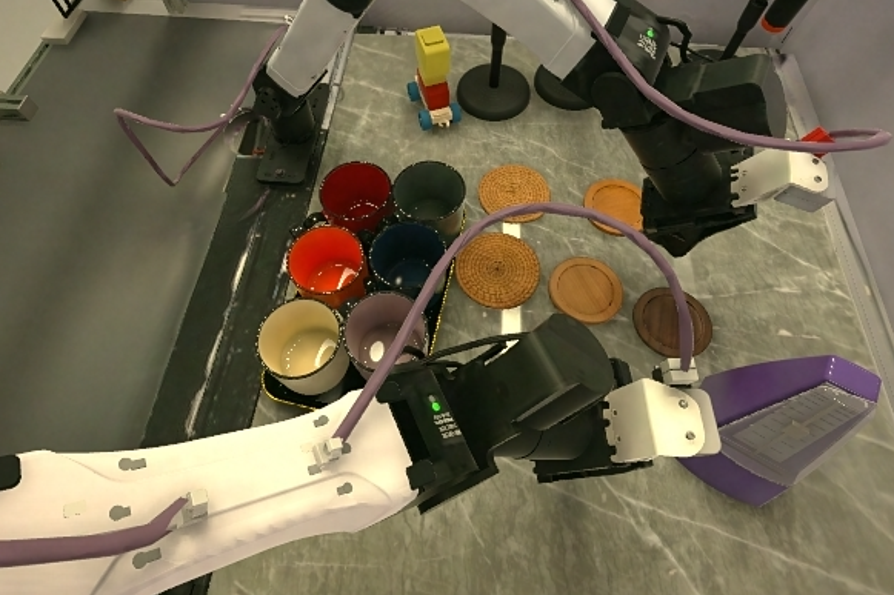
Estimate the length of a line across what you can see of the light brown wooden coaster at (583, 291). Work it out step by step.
Actual size ≈ 9.0 cm
Edges: (552, 273), (620, 307)
Apparent size = √((620 - 552)² + (307 - 273)²) = 76 px
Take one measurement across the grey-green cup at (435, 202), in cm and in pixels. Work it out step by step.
Actual size ≈ 9.2 cm
Edges: (392, 195), (464, 208)
Apparent size = √((464 - 392)² + (208 - 195)²) = 73 px
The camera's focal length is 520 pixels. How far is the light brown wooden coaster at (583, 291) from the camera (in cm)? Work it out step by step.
Distance = focal length × actual size / apparent size = 520 × 9.0 / 76 = 61.6 cm
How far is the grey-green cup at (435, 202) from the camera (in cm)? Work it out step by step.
Distance = focal length × actual size / apparent size = 520 × 9.2 / 73 = 65.5 cm
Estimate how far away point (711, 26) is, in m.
0.903
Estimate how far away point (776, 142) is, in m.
0.315
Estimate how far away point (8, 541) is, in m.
0.150
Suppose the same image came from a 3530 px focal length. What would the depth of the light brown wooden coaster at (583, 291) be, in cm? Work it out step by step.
Distance = focal length × actual size / apparent size = 3530 × 9.0 / 76 = 418.0 cm
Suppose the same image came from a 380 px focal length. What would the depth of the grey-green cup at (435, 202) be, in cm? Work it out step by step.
Distance = focal length × actual size / apparent size = 380 × 9.2 / 73 = 47.9 cm
